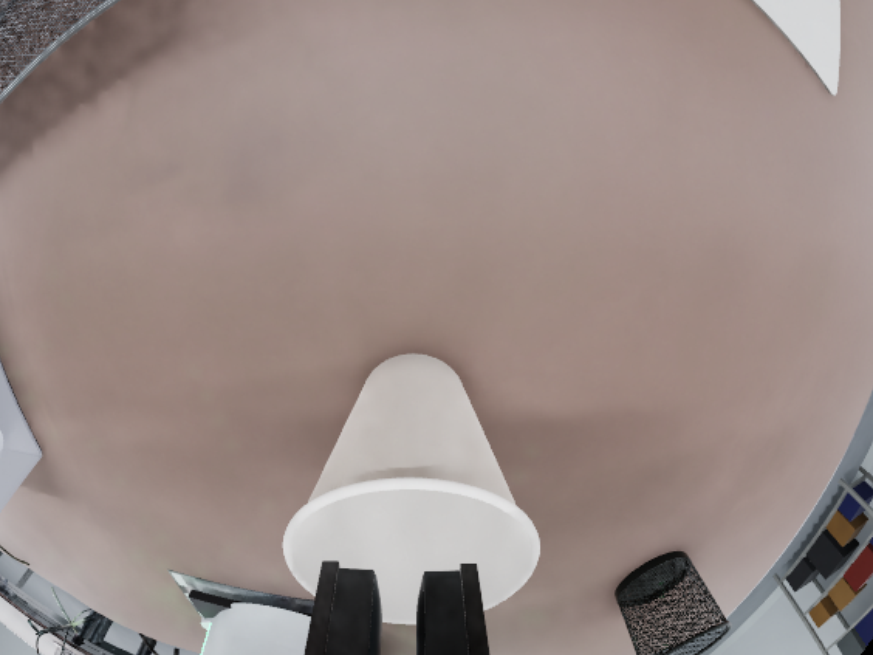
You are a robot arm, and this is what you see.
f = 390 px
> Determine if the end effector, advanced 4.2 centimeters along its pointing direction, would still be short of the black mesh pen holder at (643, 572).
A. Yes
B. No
A
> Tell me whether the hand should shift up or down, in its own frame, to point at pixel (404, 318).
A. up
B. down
A
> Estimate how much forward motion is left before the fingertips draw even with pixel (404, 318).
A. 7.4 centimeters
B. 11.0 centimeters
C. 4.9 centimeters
B
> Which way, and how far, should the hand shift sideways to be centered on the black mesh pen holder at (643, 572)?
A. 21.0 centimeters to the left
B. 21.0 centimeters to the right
B
